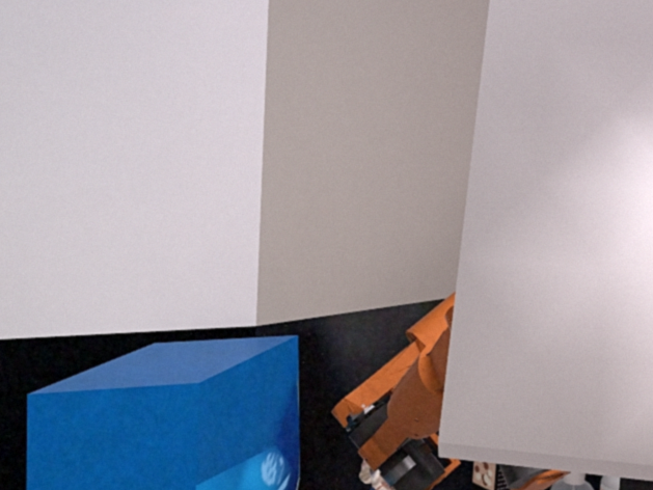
Operator: Which of the spot at pixel (x=493, y=301) and the spot at pixel (x=207, y=396) is at the front, depth-wise?
Robot: the spot at pixel (x=493, y=301)
Operator: depth of the spot at pixel (x=87, y=445)
Round it.
Robot: 146 centimeters
Operator: Is the gap between the camera and the spot at pixel (x=69, y=441) smaller than 300 centimeters?
Robot: yes
